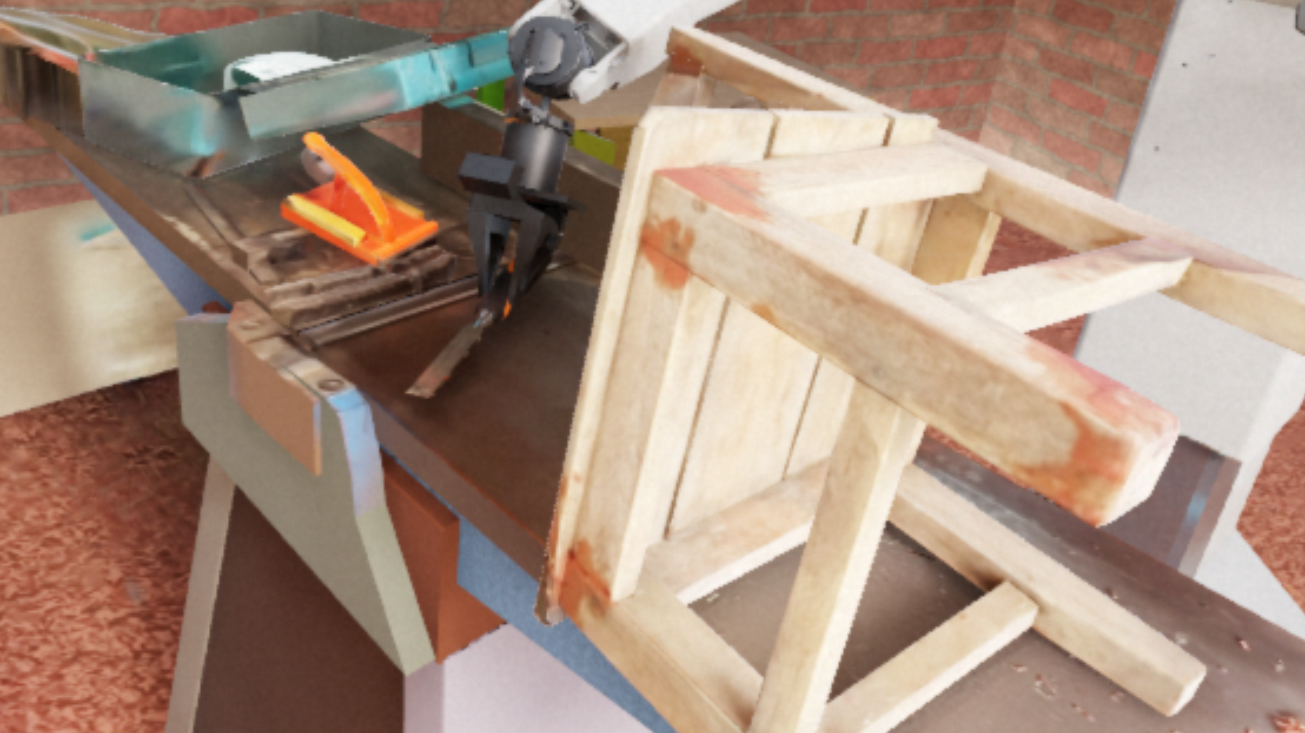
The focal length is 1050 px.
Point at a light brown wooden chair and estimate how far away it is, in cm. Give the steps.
Position in the image: (729, 451)
Opposite edges: (579, 394), (1205, 669)
Size in the image = √((1205 - 579)² + (669 - 394)²) = 684 px
Real size ≈ 39.5 cm
Distance = focal length · real size / size in the image = 1050 · 39.5 / 684 = 60.6 cm
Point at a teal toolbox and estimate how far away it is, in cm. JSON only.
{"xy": [184, 109], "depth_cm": 112.0}
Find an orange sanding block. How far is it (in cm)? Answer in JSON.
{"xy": [347, 203], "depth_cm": 104.3}
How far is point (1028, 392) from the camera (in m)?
0.367
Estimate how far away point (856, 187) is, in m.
0.549
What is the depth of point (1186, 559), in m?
1.029
